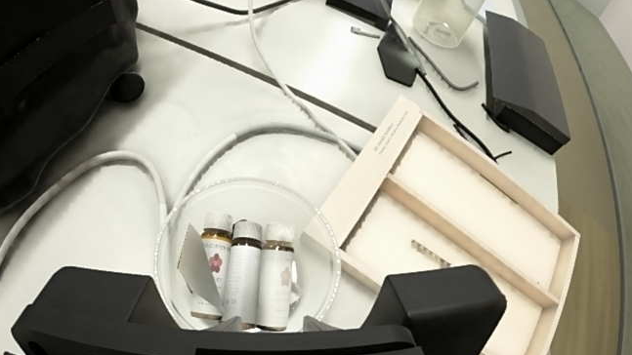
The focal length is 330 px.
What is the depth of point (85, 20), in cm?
25.8
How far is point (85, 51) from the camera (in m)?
0.270
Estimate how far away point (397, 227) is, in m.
0.291
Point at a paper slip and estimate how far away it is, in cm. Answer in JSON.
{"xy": [195, 273], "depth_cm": 20.7}
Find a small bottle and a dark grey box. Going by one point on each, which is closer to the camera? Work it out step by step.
Small bottle: at (276, 275), depth ≈ 21.6 cm
Dark grey box: at (511, 43), depth ≈ 45.9 cm
Comparison: 21.6 < 45.9
Closer to the camera: small bottle
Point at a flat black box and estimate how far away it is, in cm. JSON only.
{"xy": [371, 8], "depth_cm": 47.4}
